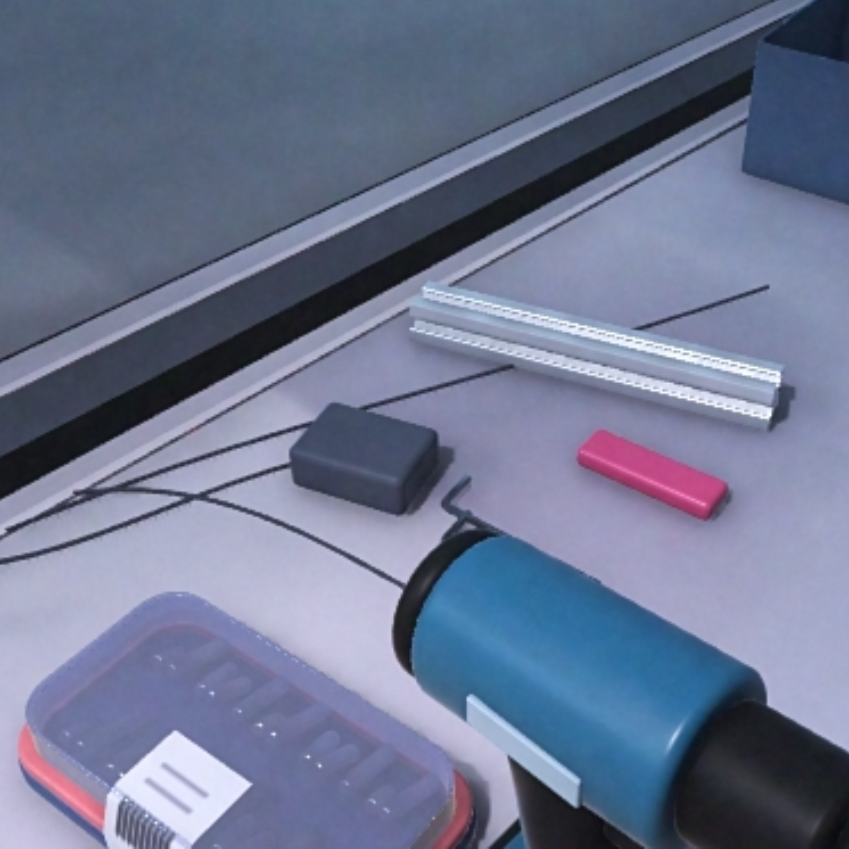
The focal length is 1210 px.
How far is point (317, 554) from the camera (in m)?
0.634
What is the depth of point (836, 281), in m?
0.857
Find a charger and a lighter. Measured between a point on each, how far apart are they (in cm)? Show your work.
Charger: pixel (360, 454), depth ~ 65.6 cm
Lighter: pixel (615, 451), depth ~ 68.4 cm
Difference across the image ~ 14.0 cm
Depth difference = 68.4 - 65.6 = 2.8 cm
Straight-line distance = sqrt(difference across the image**2 + depth difference**2) = sqrt(14.0**2 + 2.8**2) = 14.3 cm
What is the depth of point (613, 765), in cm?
31.5
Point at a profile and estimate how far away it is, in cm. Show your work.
Position in the image: (531, 347)
Edge pixels: (409, 311), (778, 398)
Size in the image = sqrt((778 - 409)**2 + (398 - 311)**2) = 379 px
Physical size ~ 23.6 cm
Distance = focal length * physical size / size in the image = 1210 * 23.6 / 379 = 75.3 cm
